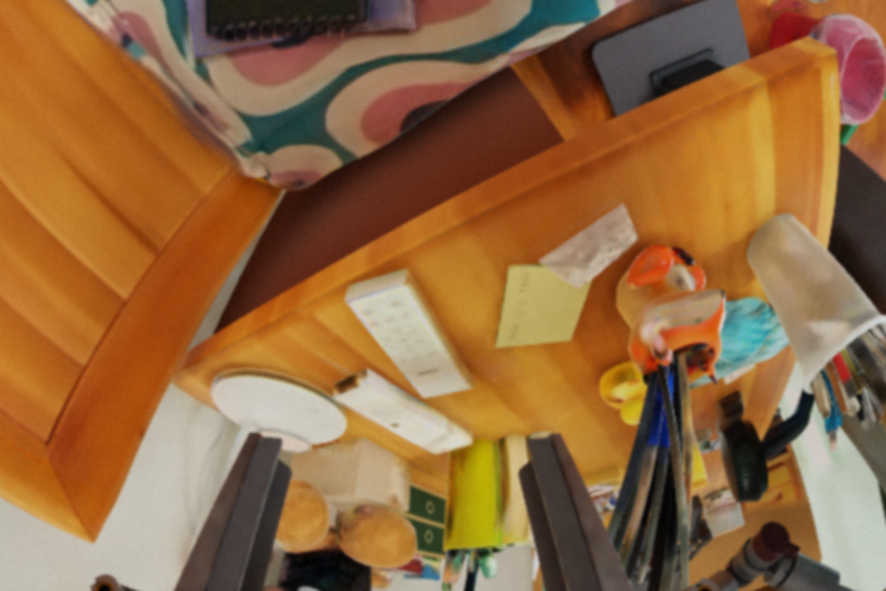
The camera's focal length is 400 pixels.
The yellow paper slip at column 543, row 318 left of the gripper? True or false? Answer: False
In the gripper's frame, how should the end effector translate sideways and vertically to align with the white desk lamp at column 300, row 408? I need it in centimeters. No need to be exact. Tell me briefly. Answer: Move the gripper 10 cm left and 15 cm down.
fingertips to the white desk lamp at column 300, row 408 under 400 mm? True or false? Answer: True
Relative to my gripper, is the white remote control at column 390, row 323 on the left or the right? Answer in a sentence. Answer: To center on the white remote control at column 390, row 323, the arm must translate left.
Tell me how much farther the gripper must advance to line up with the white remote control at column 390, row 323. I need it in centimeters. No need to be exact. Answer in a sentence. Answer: To be level with the white remote control at column 390, row 323, the gripper must still advance 12 cm.
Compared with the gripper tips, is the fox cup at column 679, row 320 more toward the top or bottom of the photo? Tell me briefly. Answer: The fox cup at column 679, row 320 is nearer the top of the photo than the gripper tips.
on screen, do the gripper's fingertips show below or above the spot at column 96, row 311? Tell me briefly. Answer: The gripper's fingertips appear below the spot at column 96, row 311 in the photo.
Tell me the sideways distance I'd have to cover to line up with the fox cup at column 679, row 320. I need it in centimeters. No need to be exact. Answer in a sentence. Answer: Lining my fingers up with the fox cup at column 679, row 320 takes a sideways move of 15 cm right.
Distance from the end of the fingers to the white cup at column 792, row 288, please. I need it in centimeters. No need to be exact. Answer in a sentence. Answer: Distance from the claw tips to the white cup at column 792, row 288 is estimated at 24 cm.
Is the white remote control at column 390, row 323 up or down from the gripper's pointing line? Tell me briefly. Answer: You'd move down.
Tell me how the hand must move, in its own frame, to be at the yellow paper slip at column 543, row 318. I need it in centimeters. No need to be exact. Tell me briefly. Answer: You'd move 10 cm right, 3 cm down and 13 cm forward.
